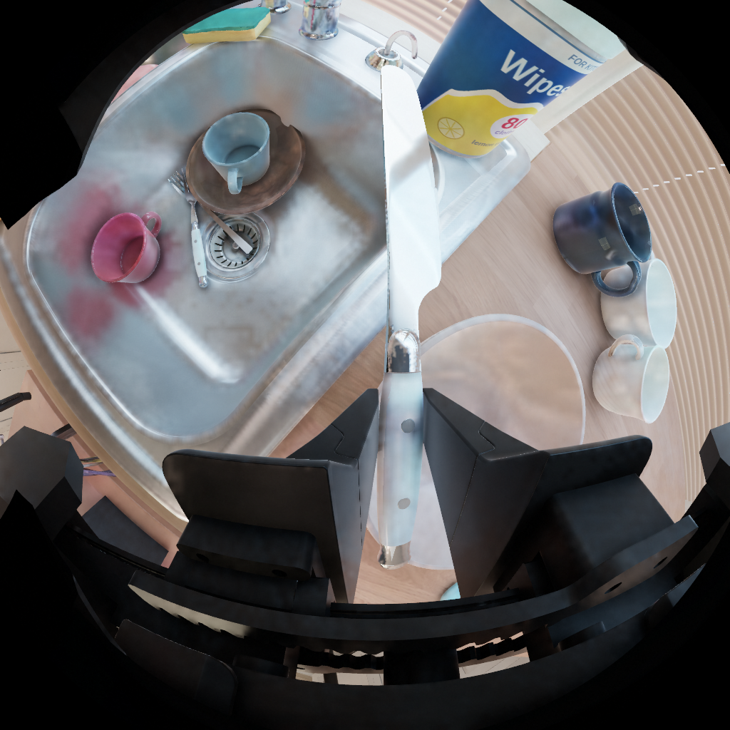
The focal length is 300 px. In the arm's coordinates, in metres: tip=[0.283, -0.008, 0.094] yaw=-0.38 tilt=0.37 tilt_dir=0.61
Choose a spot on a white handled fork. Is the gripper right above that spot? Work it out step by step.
White handled fork: at (199, 258)
Spot straight below the gripper: (349, 366)
Offset right in the picture: about -0.197 m
Offset up in the picture: about 0.144 m
Picture right, in the arm's axes = (cos(yaw), sin(yaw)) = (cos(-0.38), sin(-0.38)) = (0.929, -0.371)
Picture up, in the arm's axes = (-sin(yaw), cos(yaw)) = (0.371, 0.929)
Move = offset right * picture right + offset up * picture up = -0.197 * (0.929, -0.371) + 0.144 * (0.371, 0.929) = (-0.130, 0.207) m
New position = tip + move = (0.283, -0.008) + (-0.130, 0.207) = (0.153, 0.199) m
Distance to move = sqrt((-0.130)^2 + 0.207^2) = 0.244 m
Lined up (within 0.02 m)? 0.244 >= 0.02, so no
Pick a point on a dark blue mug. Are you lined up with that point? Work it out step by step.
Dark blue mug: at (625, 236)
Spot straight below the gripper: (349, 366)
Offset right in the picture: about 0.316 m
Offset up in the picture: about 0.151 m
Picture right, in the arm's axes = (cos(yaw), sin(yaw)) = (cos(-0.38), sin(-0.38)) = (0.929, -0.371)
Picture up, in the arm's axes = (-sin(yaw), cos(yaw)) = (0.371, 0.929)
Move = offset right * picture right + offset up * picture up = 0.316 * (0.929, -0.371) + 0.151 * (0.371, 0.929) = (0.350, 0.023) m
New position = tip + move = (0.283, -0.008) + (0.350, 0.023) = (0.633, 0.015) m
Distance to move = sqrt(0.350^2 + 0.023^2) = 0.351 m
Lined up (within 0.02 m)? 0.351 >= 0.02, so no
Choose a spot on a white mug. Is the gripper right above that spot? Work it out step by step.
White mug: at (628, 385)
Spot straight below the gripper: (349, 366)
Offset right in the picture: about 0.295 m
Offset up in the picture: about -0.023 m
Picture right, in the arm's axes = (cos(yaw), sin(yaw)) = (cos(-0.38), sin(-0.38)) = (0.929, -0.371)
Picture up, in the arm's axes = (-sin(yaw), cos(yaw)) = (0.371, 0.929)
Move = offset right * picture right + offset up * picture up = 0.295 * (0.929, -0.371) + (-0.023) * (0.371, 0.929) = (0.266, -0.131) m
New position = tip + move = (0.283, -0.008) + (0.266, -0.131) = (0.549, -0.139) m
Distance to move = sqrt(0.266^2 + (-0.131)^2) = 0.297 m
Lined up (within 0.02 m)? 0.297 >= 0.02, so no
